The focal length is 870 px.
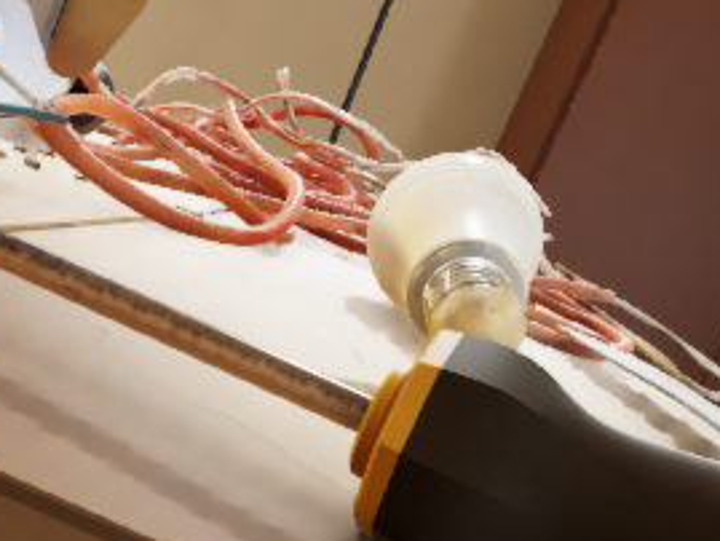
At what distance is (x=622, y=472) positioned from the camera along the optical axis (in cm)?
9.0

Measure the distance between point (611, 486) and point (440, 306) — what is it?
5.84 inches

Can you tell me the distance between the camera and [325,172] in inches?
20.33

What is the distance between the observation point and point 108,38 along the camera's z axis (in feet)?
0.855

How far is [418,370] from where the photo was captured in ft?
0.305

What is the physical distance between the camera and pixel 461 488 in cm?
8.7

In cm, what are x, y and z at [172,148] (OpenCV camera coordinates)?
(-6.6, -4.1, 30.6)

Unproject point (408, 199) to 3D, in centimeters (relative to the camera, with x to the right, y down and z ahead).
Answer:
(1.5, -2.2, 29.2)

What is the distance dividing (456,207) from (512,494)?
0.195 metres

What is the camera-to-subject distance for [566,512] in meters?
0.088

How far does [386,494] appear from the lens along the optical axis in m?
0.091

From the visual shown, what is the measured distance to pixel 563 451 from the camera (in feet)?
0.296

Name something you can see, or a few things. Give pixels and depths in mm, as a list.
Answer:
- white light bulb (472,263): 251 mm
- white cord (354,172): 479 mm
